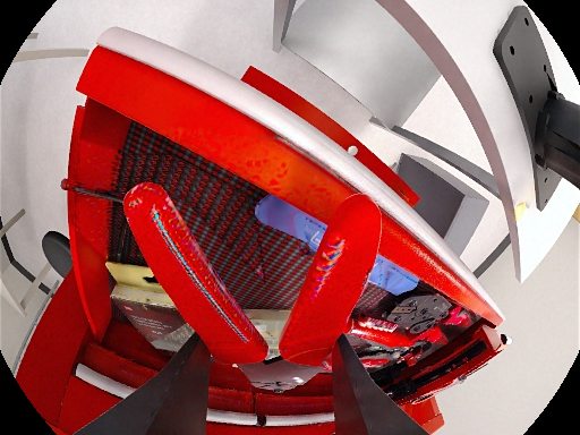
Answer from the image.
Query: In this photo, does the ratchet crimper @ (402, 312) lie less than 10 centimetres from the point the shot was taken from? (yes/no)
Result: no
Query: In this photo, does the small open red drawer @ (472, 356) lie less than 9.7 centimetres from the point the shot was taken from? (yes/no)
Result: no
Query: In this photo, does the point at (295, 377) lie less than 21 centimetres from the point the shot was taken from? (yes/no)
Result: yes
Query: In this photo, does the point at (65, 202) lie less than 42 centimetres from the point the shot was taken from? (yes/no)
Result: no
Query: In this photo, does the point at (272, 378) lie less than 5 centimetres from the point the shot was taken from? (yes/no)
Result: no
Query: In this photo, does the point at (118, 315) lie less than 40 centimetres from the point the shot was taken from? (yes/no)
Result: yes
